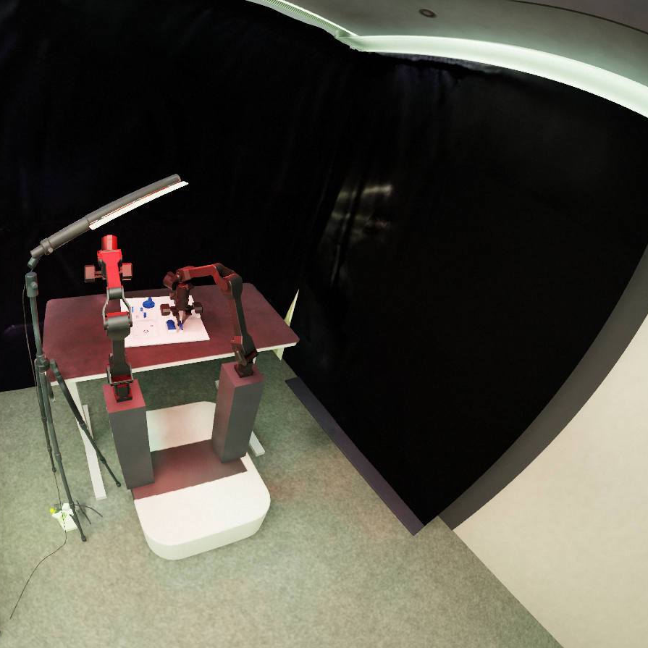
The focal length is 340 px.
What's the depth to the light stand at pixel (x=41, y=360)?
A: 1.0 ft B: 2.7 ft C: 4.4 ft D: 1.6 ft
B
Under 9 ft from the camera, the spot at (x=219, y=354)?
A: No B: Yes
B
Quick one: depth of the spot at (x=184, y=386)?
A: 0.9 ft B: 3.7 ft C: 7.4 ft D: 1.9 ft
C
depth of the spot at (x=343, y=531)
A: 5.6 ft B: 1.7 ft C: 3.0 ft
A
